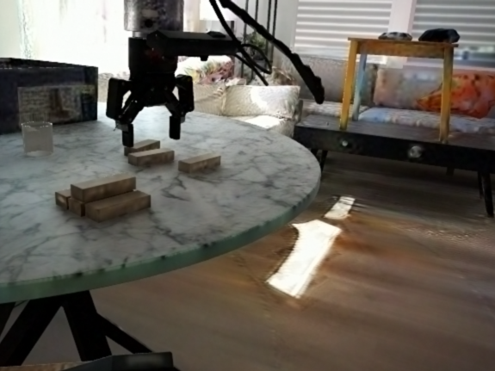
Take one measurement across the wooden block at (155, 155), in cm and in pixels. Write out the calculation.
True span: about 7.9 cm
Opposite edges: (128, 160), (174, 153)
Span in pixels = sqrt((174 - 128)^2 + (160 - 153)^2) = 47 px
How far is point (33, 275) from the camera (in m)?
0.40
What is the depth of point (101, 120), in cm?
108.9
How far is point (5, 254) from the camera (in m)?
0.44
